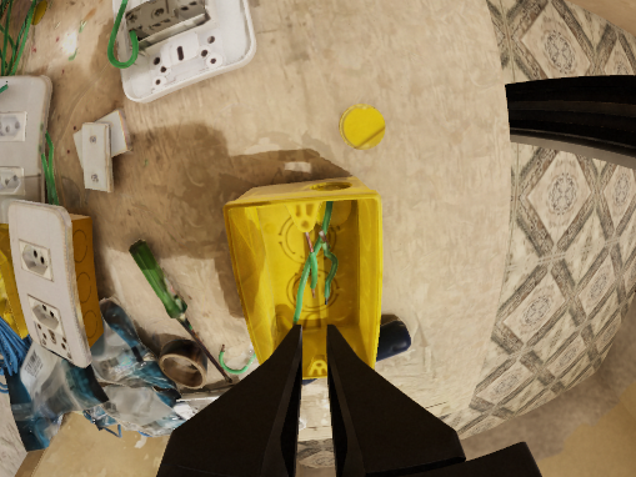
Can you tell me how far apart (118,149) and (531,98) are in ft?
1.755

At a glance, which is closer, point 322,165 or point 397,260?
point 322,165

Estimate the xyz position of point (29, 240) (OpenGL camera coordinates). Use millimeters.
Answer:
(-200, -1, -116)

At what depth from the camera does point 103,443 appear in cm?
34.1

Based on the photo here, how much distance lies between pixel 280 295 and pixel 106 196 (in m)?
0.141

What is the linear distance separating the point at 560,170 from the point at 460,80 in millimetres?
1246

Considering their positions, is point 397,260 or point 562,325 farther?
point 562,325

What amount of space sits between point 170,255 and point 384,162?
0.148 meters

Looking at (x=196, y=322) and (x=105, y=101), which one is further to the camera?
(x=196, y=322)

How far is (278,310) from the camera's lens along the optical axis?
17.8 centimetres

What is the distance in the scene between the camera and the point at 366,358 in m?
0.156

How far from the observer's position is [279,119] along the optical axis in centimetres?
13.9

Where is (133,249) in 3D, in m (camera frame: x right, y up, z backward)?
(-0.121, -0.007, -0.153)

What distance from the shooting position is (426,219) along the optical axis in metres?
0.161

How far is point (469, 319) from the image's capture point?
19.3 cm

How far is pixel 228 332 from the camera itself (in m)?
0.193

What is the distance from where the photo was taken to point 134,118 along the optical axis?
13.3cm
